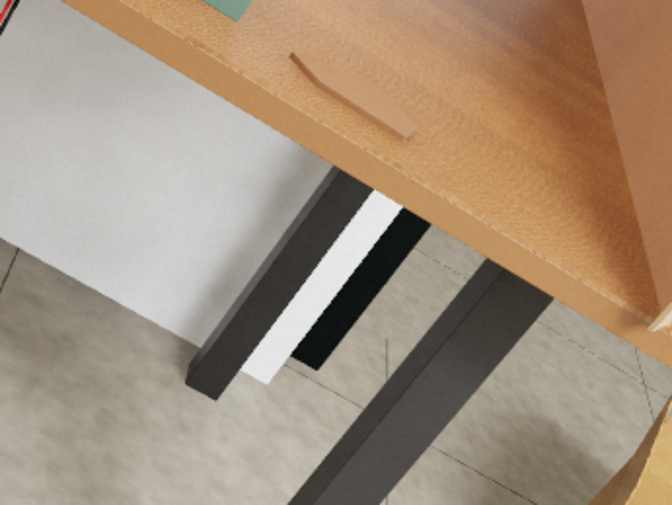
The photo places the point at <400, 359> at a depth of 2.46 m.
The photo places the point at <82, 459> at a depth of 1.81 m.
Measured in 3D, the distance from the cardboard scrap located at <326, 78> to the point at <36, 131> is 1.01 m.
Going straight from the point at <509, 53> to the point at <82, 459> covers 0.75 m.
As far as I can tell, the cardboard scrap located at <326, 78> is 1.06 m from the camera.
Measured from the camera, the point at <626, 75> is 1.45 m away.
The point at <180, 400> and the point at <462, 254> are 1.03 m apart.
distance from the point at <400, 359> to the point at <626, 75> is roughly 1.08 m
